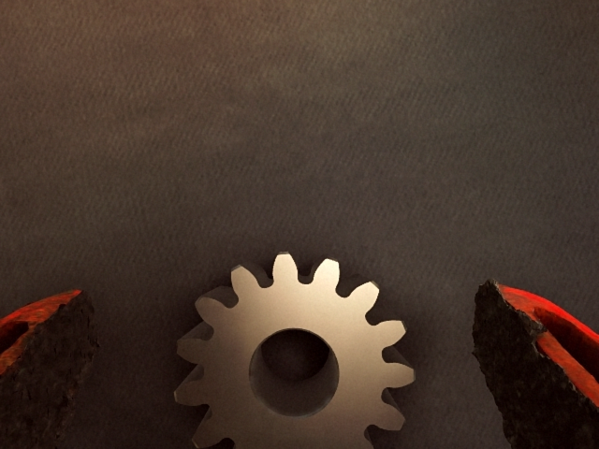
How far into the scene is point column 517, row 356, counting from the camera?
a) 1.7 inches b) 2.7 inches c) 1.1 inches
b
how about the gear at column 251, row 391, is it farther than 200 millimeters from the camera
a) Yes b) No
b
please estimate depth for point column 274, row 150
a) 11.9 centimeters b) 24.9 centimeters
a
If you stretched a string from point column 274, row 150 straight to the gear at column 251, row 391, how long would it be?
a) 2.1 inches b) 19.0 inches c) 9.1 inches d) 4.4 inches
a
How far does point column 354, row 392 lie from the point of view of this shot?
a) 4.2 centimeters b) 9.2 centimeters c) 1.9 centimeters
b
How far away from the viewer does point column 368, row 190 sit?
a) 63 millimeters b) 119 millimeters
b
